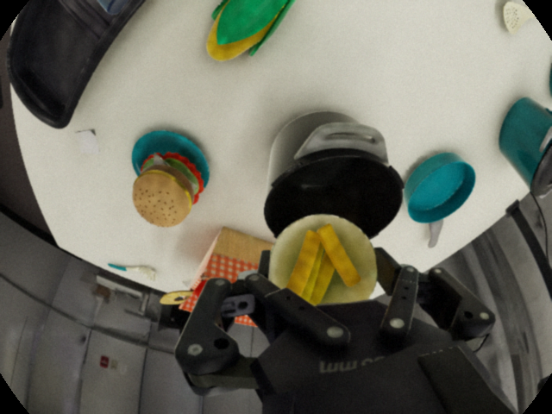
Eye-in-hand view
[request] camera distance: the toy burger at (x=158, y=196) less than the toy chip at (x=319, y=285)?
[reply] no
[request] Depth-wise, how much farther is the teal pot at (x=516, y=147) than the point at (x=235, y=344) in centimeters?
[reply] 8.3 cm
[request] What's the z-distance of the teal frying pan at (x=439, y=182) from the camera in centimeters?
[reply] 25.1 cm
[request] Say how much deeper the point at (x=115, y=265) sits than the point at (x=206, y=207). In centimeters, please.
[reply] 14.9 cm
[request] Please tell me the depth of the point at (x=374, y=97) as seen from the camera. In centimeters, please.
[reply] 18.1 cm
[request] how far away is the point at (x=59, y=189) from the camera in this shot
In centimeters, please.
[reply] 26.2 cm
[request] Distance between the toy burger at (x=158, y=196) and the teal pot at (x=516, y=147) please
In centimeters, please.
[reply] 41.7 cm
